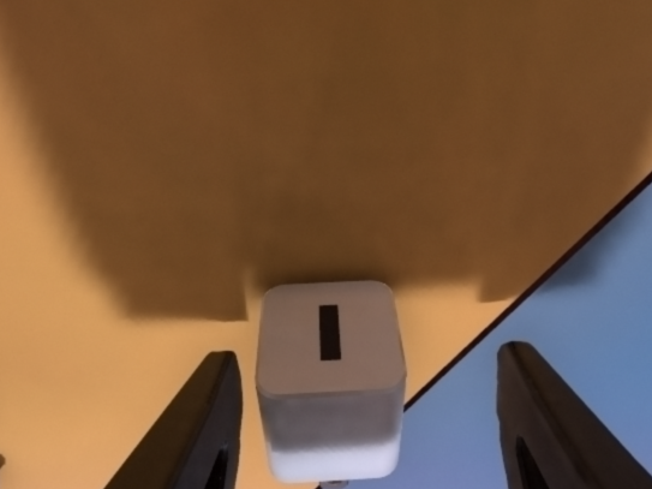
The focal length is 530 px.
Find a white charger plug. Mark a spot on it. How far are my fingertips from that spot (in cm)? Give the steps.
Where the fingertips would meet: at (367, 365), depth ≈ 10.0 cm
White charger plug: at (318, 383), depth ≈ 8.6 cm
Ahead = object depth - fingertip depth = 8.6 - 10.0 = -1.4 cm
Right of the fingertips ≈ -0.9 cm
Down from the fingertips ≈ -0.2 cm
Distance = √(ahead² + right² + down²) = √((-1.4)² + (-0.9)² + (-0.2)²) = 1.7 cm
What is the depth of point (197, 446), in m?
0.073
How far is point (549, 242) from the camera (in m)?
0.104
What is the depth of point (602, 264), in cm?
10.8
